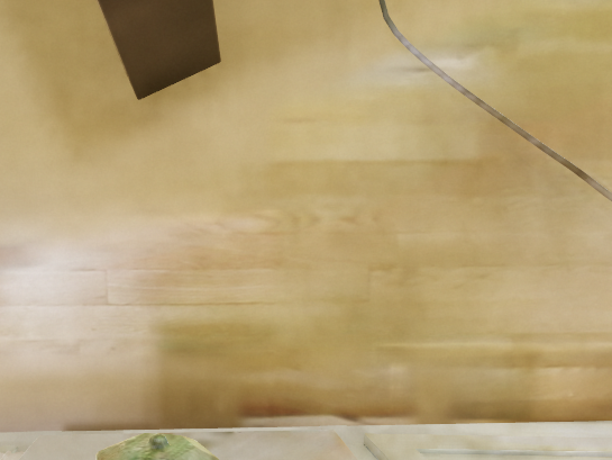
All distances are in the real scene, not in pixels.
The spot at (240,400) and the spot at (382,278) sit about 314 mm from each other.
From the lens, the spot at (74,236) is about 826 mm away.
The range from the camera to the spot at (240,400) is 871 mm.
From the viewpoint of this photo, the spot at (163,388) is 845 mm away.
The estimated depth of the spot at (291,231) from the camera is 902 mm.
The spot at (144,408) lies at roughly 836 mm from the camera.
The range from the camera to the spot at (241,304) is 879 mm.
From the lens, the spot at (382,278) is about 931 mm away.
